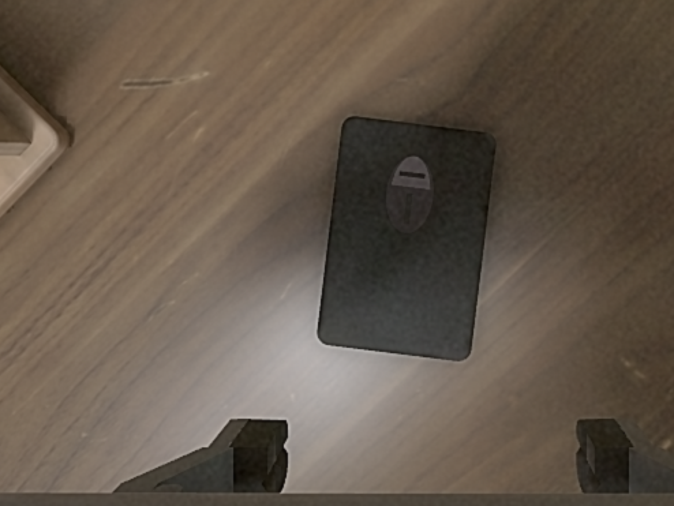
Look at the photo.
Roughly how far is the flat black rectangle at x=408, y=194 from pixel x=399, y=126 in the actual scene? Answer in mm.
29 mm.
Roughly how far is pixel x=362, y=3 from pixel x=666, y=201 in the actual scene? Answer in mm.
157 mm.
Roughly how far is pixel x=93, y=236 from pixel x=389, y=359 in the actual scene? Answer in mm.
140 mm.
